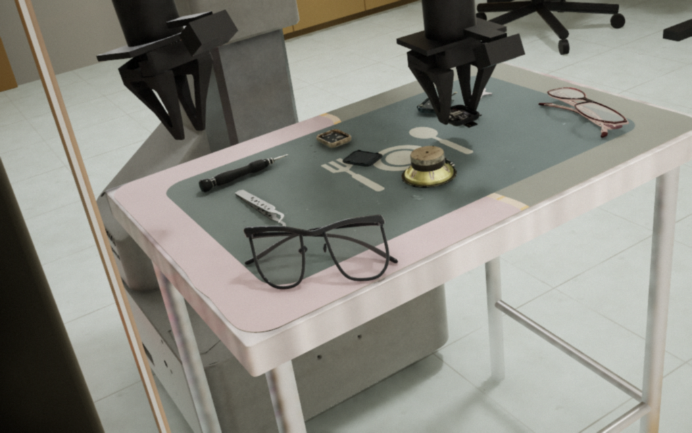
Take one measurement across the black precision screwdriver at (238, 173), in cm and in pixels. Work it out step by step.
Real span ~ 9.6 cm
Opposite edges: (199, 187), (274, 161)
Span in the image = sqrt((274 - 199)**2 + (187 - 161)**2) = 79 px
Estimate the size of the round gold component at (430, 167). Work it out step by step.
Real span ~ 4.8 cm
Opposite edges: (409, 167), (453, 167)
Span in the image = 453 - 409 = 44 px
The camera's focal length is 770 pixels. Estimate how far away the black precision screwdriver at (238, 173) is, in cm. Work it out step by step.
Depth = focal length * real span / span in the image = 770 * 9.6 / 79 = 93.6 cm
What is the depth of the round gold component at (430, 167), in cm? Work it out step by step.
Depth = focal length * real span / span in the image = 770 * 4.8 / 44 = 84.0 cm
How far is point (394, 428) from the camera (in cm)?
133.5
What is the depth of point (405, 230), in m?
0.74
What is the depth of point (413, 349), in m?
1.39
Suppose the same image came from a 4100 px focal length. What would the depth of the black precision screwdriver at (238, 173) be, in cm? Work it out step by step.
Depth = focal length * real span / span in the image = 4100 * 9.6 / 79 = 498.2 cm
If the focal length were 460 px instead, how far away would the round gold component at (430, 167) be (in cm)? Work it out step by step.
Depth = focal length * real span / span in the image = 460 * 4.8 / 44 = 50.2 cm
